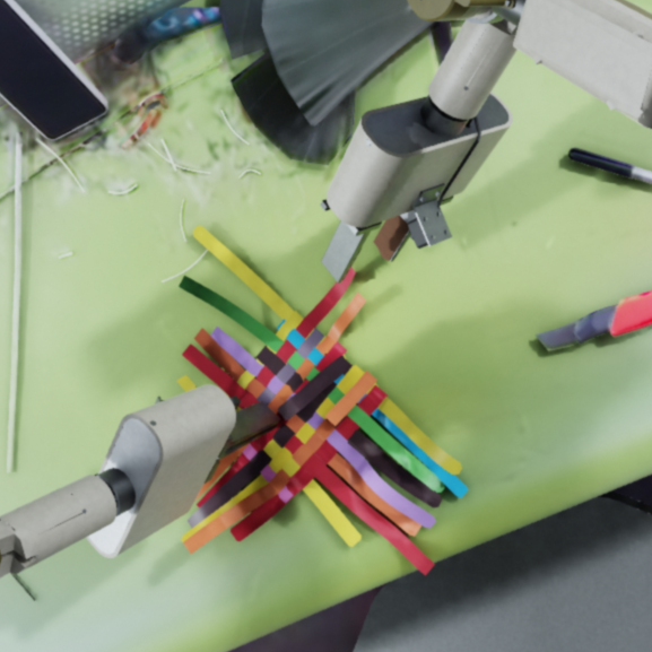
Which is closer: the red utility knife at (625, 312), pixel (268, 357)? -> the red utility knife at (625, 312)
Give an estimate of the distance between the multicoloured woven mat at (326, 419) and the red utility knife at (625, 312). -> ~12 inches
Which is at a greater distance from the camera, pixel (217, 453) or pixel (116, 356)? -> pixel (116, 356)
